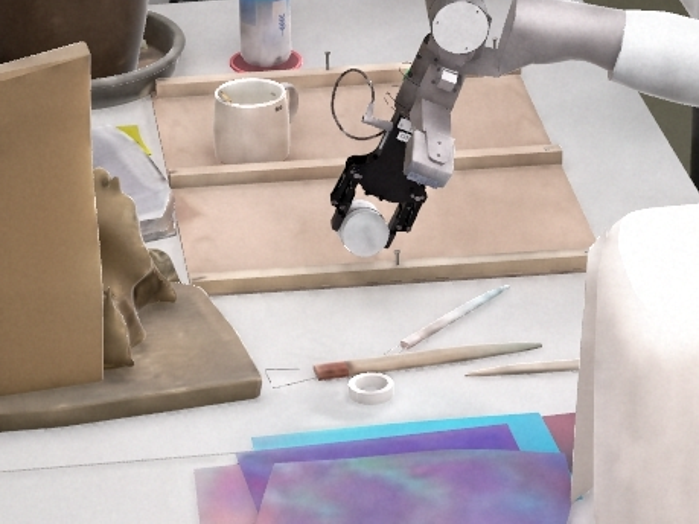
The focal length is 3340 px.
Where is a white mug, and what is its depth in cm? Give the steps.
Position in the image: (259, 139)
Opposite edges: (213, 121), (292, 121)
Apparent size = 292 - 213 = 79 px
True size: about 9.2 cm
Distance from the camera = focal length * true size / apparent size = 3340 * 9.2 / 79 = 389.0 cm
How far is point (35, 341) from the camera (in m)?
3.31
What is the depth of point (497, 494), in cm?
317.1
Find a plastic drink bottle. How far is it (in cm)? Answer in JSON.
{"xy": [267, 14], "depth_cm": 411.1}
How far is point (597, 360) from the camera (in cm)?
307.0
